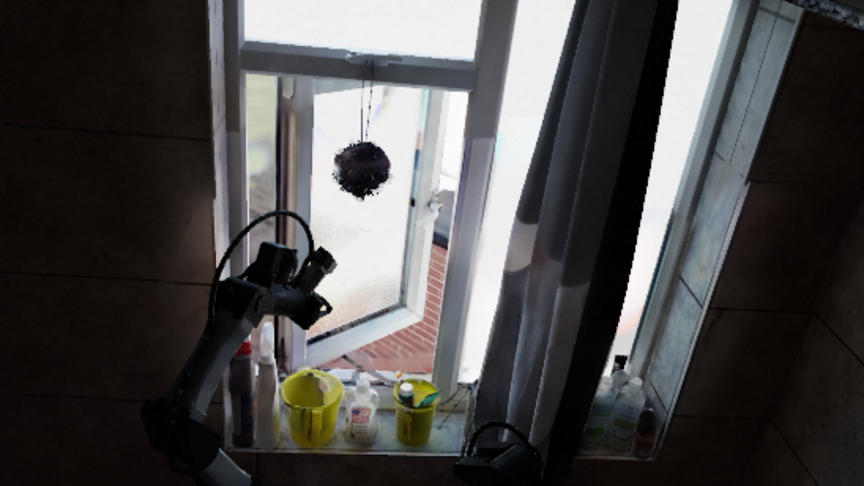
The distance separating the dark bottle near (x=240, y=400) and the grey shower curtain near (x=549, y=377) is roughly 0.69 m.
Between the black bath pouf and the shampoo bottle near (x=615, y=439), the one closer to the camera is the black bath pouf.
The real-world width of the yellow jug near (x=314, y=420) is close to 0.12 m.
The distance between the lens and the dark bottle near (x=240, y=400) is 1.64 m.
The distance from the camera to the grey shower curtain near (x=549, y=377) is 1.39 m.
